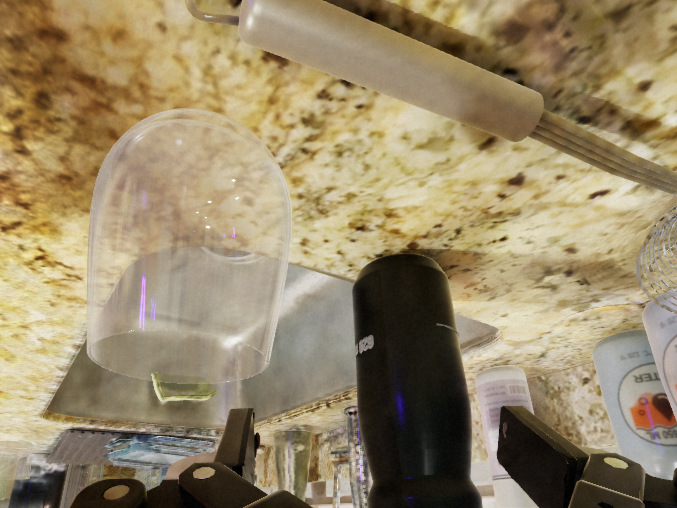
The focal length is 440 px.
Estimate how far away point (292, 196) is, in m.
0.248
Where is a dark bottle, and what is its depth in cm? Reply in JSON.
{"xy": [409, 366], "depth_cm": 26.4}
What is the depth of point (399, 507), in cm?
23.9
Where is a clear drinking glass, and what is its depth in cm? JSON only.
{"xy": [154, 259], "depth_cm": 14.6}
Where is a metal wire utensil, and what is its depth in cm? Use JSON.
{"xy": [466, 93], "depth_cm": 16.4}
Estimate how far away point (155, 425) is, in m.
0.922
